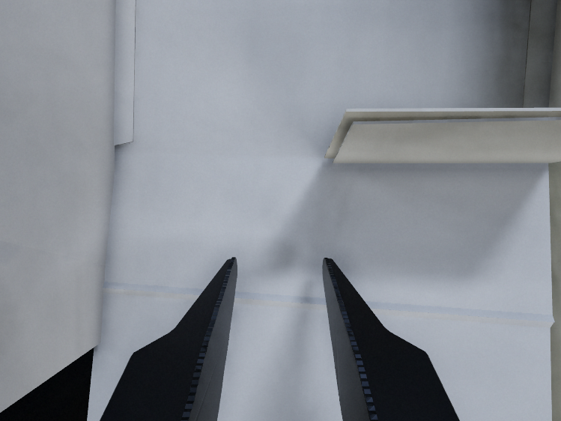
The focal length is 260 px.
The z-distance from the camera to the point at 498,105 is 4 inches.
The point at 458,201 lies at roughly 4 inches from the camera.
In camera coordinates, the point at 510,315 has a depth of 3 inches.
The direct distance between the point at 123,197 and the point at 272,383 works out to 3 inches.
The segment joining the point at 512,28 and the point at 498,105 has a length of 1 inch.
From the lens, the point at 272,383 is about 4 inches away.
